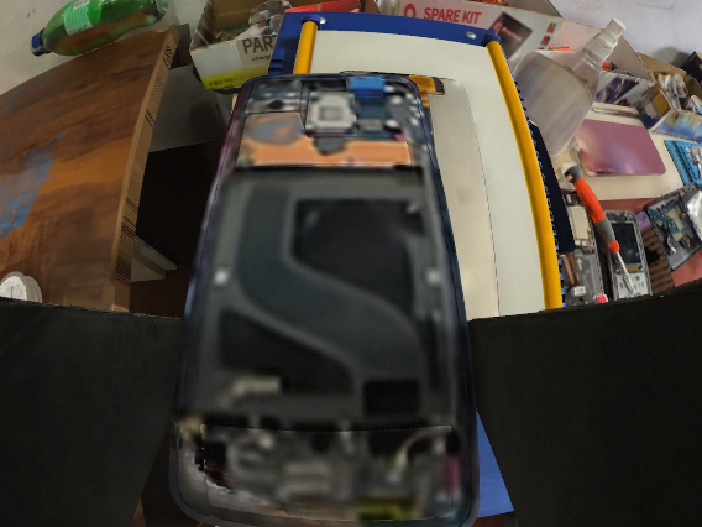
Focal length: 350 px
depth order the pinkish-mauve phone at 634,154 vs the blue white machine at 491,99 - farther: pinkish-mauve phone
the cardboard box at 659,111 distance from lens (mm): 301
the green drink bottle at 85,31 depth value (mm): 212
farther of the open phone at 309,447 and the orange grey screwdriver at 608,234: orange grey screwdriver
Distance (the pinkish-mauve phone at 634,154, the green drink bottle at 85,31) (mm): 598
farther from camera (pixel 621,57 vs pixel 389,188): pixel 621,57
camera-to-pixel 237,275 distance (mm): 91
